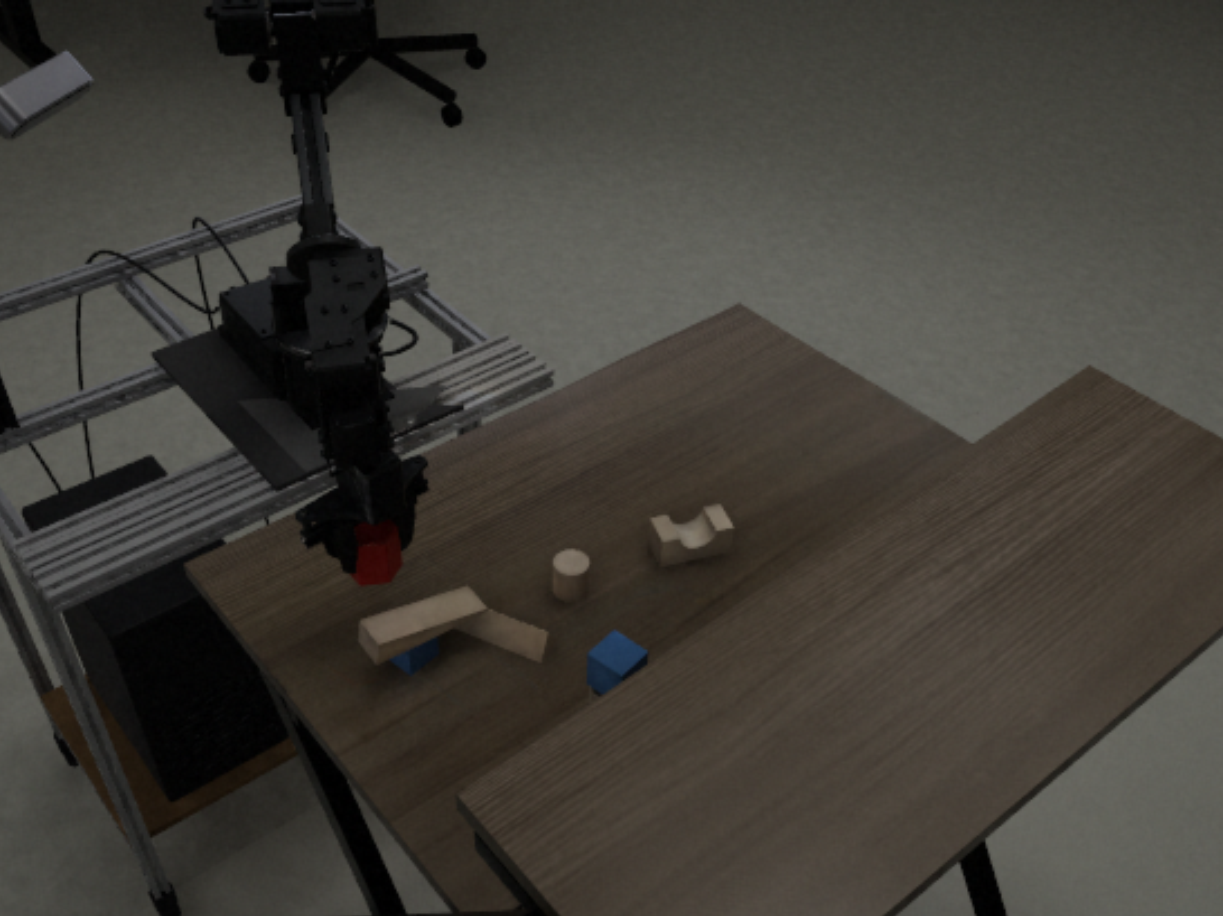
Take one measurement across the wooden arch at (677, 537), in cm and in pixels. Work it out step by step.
Actual size ≈ 7.2 cm
Endpoints: (647, 543), (734, 526)
Apparent size = sqrt((734 - 647)^2 + (543 - 526)^2) = 89 px
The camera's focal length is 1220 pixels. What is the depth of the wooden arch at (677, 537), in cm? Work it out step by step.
Distance from the camera = focal length * actual size / apparent size = 1220 * 7.2 / 89 = 98.7 cm
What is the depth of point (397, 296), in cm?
130.2
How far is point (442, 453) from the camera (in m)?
1.086
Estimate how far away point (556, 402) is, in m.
1.144
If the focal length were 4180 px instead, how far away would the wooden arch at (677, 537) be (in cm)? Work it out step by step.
Distance from the camera = focal length * actual size / apparent size = 4180 * 7.2 / 89 = 338.2 cm
